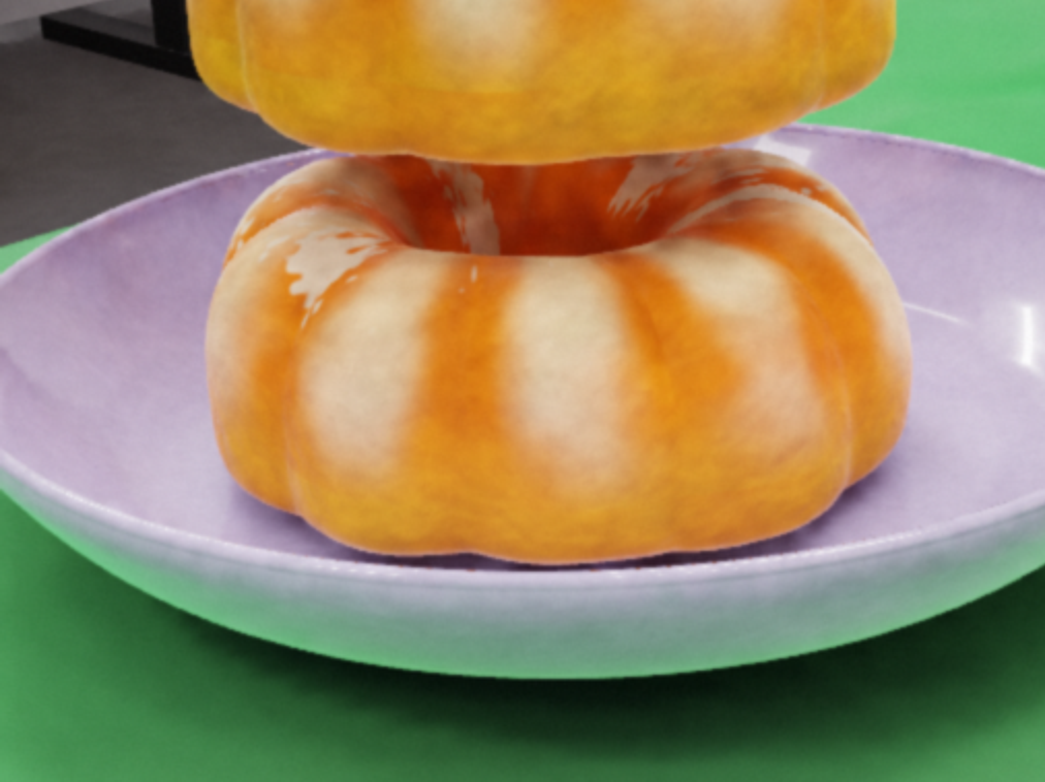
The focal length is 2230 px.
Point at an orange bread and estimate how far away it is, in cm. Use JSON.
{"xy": [374, 411], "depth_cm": 31.3}
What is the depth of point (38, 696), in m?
0.310
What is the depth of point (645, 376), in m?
0.311
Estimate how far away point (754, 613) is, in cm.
27.4
